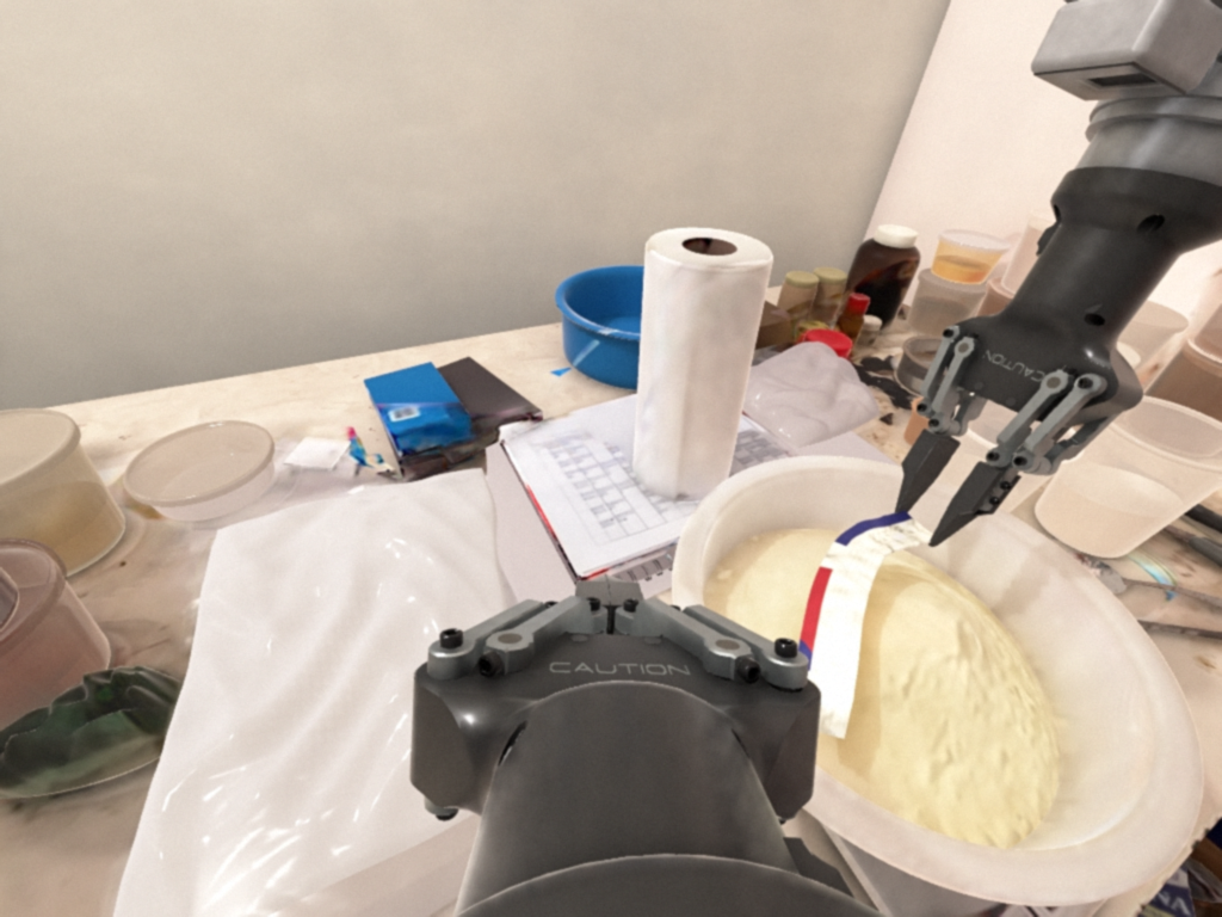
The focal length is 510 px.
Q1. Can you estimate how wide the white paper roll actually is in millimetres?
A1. 95 mm

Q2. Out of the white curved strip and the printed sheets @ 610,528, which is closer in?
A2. the white curved strip

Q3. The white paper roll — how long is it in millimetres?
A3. 243 mm

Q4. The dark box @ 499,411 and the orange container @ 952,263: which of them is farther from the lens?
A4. the orange container

